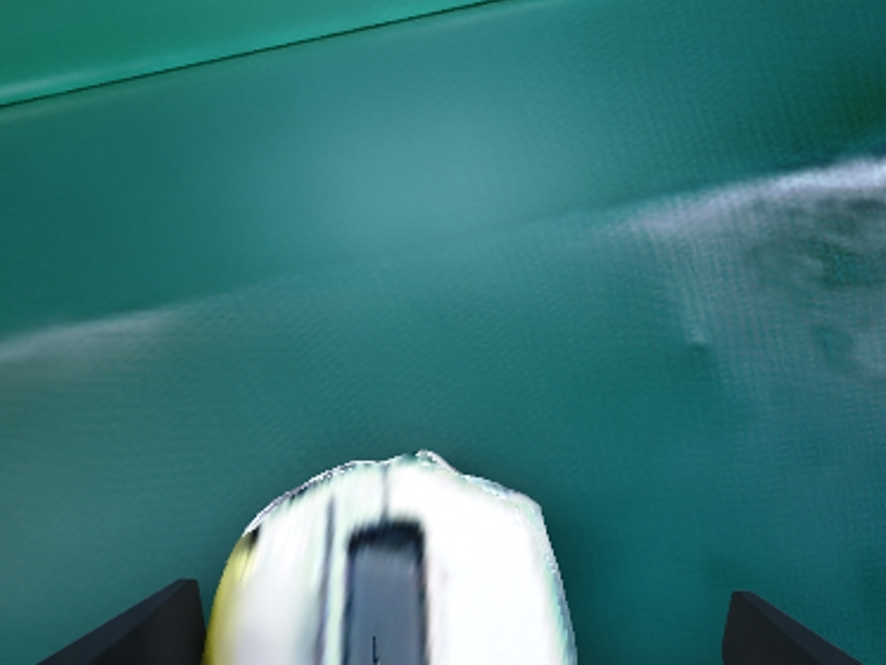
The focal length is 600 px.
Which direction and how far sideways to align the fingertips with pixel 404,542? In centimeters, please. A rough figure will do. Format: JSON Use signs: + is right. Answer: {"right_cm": -1}
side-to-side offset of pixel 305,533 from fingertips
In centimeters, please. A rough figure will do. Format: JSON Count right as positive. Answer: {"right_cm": -3}
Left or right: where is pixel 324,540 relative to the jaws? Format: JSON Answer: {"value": "left"}
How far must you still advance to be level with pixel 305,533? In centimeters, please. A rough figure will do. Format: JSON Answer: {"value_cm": 1}
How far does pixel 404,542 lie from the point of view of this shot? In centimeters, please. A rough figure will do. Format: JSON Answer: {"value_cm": 11}
